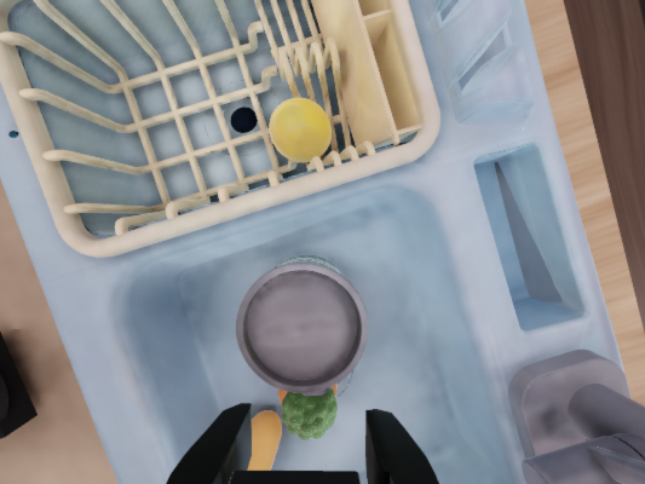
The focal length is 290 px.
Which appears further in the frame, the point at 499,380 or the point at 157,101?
the point at 157,101

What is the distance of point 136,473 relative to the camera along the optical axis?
147 millimetres

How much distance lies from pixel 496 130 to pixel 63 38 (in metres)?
0.232

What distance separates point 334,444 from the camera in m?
0.205

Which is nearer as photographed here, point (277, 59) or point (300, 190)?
point (300, 190)

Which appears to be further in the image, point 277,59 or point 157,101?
point 157,101

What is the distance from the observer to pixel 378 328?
20.0 centimetres

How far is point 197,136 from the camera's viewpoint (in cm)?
19.0

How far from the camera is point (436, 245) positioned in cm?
15.5

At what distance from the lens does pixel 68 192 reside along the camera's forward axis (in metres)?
0.134

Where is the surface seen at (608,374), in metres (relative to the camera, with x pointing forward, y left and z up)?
(0.137, -0.137, -0.064)

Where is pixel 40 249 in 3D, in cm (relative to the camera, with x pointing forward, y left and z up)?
(13.9, 13.7, -0.4)

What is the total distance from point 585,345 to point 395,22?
0.605 feet

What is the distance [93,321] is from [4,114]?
106 millimetres

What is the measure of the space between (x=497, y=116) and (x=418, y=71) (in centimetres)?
4.2

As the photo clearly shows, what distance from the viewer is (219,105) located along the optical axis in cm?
18.2

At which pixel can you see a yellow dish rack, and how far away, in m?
(396, 93), 0.151 m

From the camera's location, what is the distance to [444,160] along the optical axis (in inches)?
5.49
